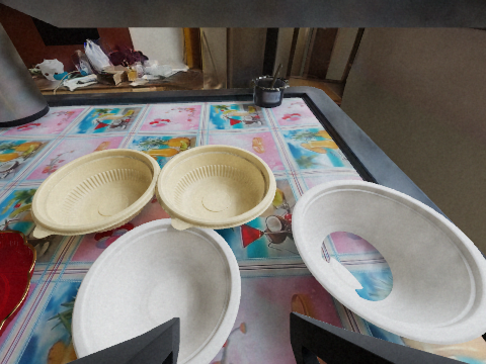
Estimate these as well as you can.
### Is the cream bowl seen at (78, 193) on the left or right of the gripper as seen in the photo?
Left!

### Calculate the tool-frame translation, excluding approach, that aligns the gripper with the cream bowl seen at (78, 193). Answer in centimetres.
Shift 21.3 centimetres to the left and 6.1 centimetres up.

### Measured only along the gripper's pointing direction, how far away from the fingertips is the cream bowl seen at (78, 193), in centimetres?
Close to 20.1 centimetres.

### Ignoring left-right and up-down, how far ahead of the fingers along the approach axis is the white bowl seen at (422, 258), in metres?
Approx. 0.110 metres.

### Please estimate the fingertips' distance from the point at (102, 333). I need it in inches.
5.0 inches away.

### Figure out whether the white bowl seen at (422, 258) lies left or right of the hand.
Confirmed: right.

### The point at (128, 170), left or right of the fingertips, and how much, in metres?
Around 0.152 metres to the left.

